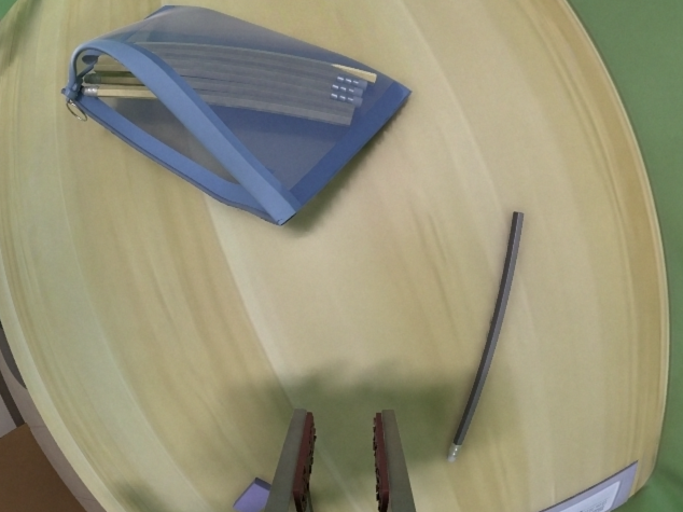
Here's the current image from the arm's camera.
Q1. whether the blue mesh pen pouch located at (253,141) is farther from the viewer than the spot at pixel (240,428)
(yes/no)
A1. no

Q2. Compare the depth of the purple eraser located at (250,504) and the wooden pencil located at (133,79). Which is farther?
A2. purple eraser

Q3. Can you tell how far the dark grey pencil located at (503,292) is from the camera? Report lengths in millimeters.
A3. 181

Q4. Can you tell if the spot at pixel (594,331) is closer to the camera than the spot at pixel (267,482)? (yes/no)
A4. yes

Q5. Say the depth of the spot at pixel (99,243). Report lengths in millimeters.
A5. 203

